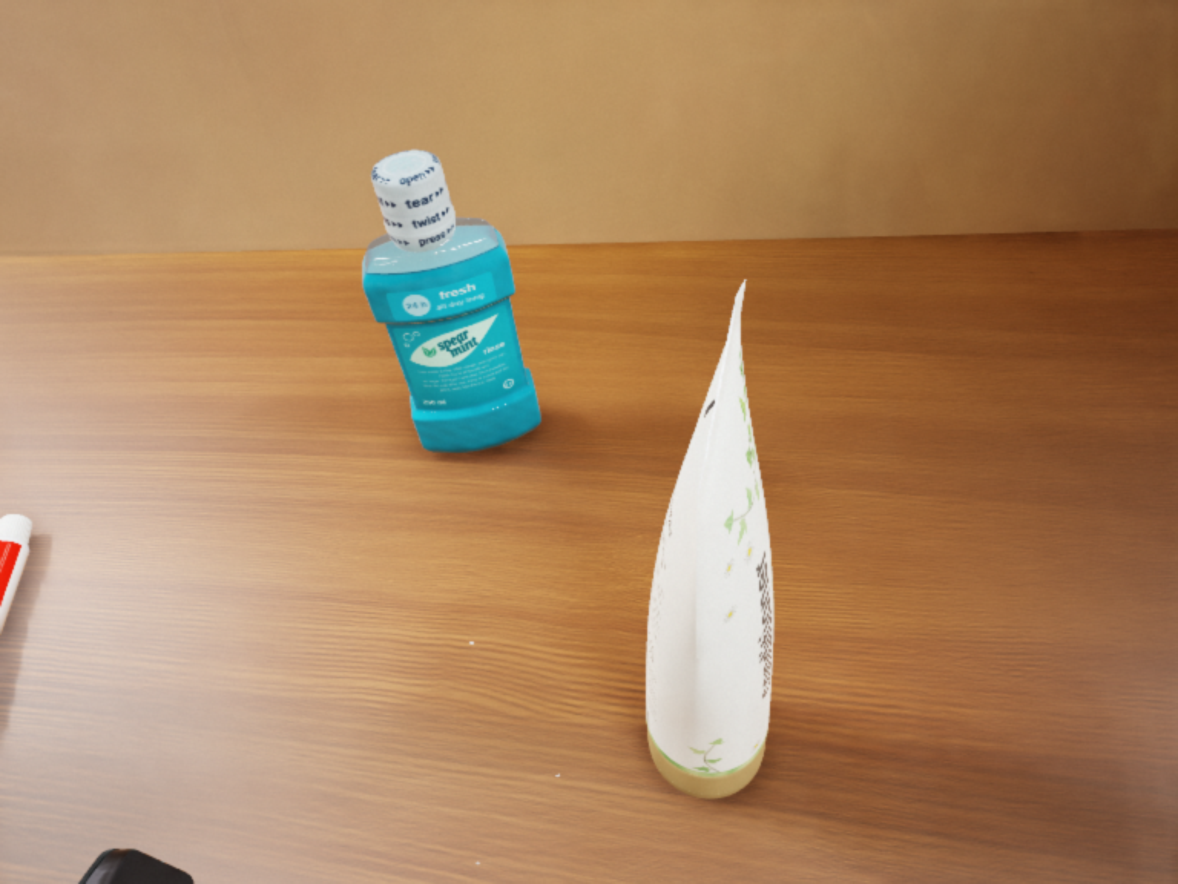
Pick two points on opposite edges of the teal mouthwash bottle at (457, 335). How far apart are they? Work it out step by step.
True size ≈ 6.6 cm
Opposite edges: (394, 351), (515, 322)
Size in pixels = √((515 - 394)² + (351 - 322)²) = 124 px
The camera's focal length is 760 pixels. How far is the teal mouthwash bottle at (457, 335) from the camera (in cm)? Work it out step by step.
Distance = focal length · true size / size in pixels = 760 · 6.6 / 124 = 40.5 cm
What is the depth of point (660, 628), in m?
0.225
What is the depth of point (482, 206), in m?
0.590
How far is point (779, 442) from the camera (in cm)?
43.9
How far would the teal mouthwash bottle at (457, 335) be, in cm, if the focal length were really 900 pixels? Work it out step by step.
Distance = focal length · true size / size in pixels = 900 · 6.6 / 124 = 47.9 cm
